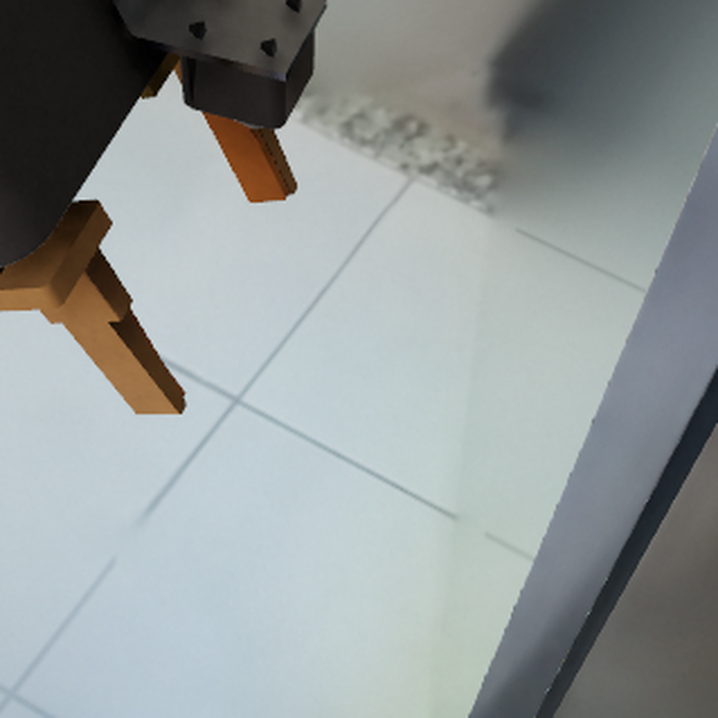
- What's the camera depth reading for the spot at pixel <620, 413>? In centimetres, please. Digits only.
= 74.8
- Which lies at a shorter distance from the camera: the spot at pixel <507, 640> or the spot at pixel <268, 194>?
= spot at pixel <268, 194>
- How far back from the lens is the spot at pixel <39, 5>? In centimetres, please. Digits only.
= 27.8
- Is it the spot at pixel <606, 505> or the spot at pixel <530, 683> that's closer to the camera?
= spot at pixel <606, 505>
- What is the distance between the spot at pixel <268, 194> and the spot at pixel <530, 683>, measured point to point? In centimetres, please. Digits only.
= 70.9
